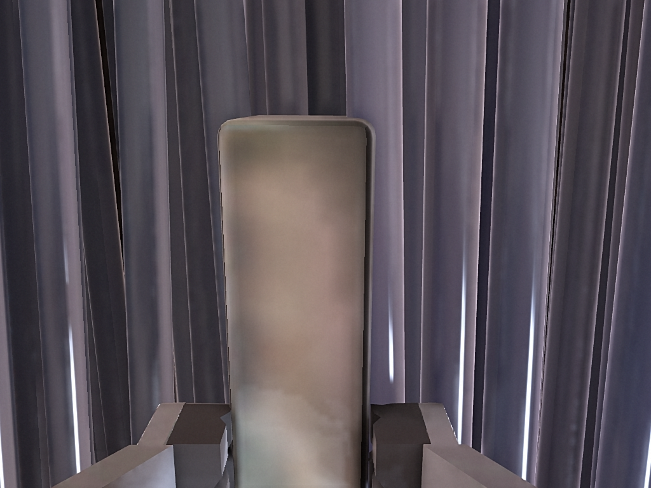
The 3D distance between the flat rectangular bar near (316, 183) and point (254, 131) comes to 0.014 m.
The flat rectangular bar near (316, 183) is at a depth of 0.099 m.
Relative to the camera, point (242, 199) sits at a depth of 0.102 m.
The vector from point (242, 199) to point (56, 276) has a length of 0.056 m.
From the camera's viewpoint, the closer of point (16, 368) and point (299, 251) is point (299, 251).
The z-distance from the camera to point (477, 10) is 0.098 m.
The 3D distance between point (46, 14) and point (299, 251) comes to 0.071 m.
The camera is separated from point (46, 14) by 0.118 m.
